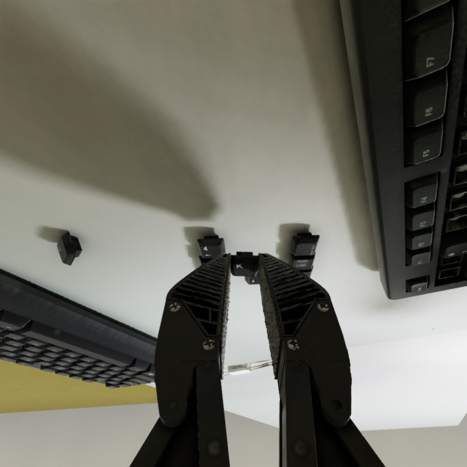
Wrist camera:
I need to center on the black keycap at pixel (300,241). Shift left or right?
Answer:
Right
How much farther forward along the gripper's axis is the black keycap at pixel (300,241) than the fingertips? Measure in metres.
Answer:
0.014 meters
